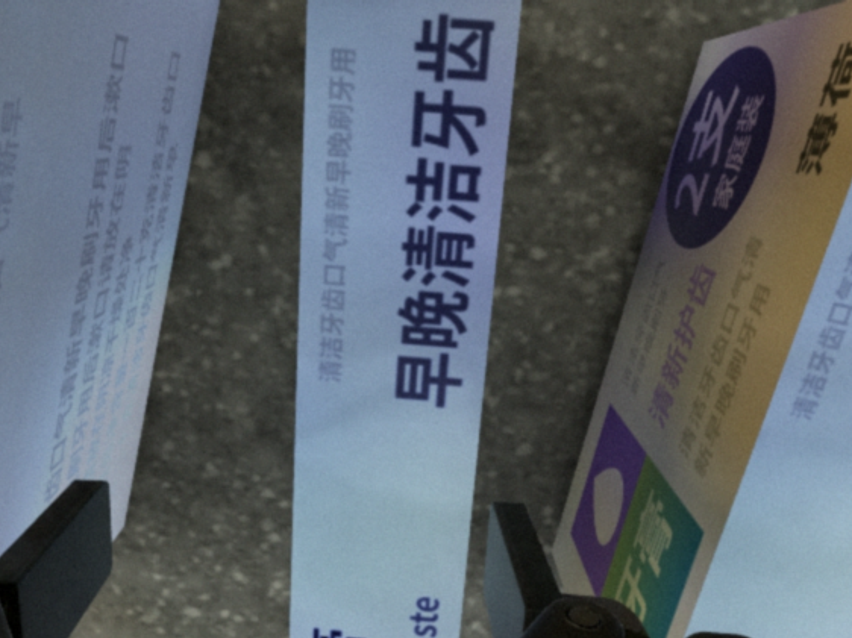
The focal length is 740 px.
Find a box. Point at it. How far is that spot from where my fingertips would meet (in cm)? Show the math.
Where the fingertips would meet: at (305, 511), depth ≈ 16.4 cm
Box: at (405, 487), depth ≈ 20.2 cm
Ahead = object depth - fingertip depth = 20.2 - 16.4 = 3.8 cm
Right of the fingertips ≈ 2.3 cm
Down from the fingertips ≈ 0.3 cm
Total distance = √(ahead² + right² + down²) = √(3.8² + 2.3² + 0.3²) = 4.5 cm
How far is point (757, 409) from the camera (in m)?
0.197
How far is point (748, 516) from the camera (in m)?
0.200
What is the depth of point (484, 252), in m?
0.185
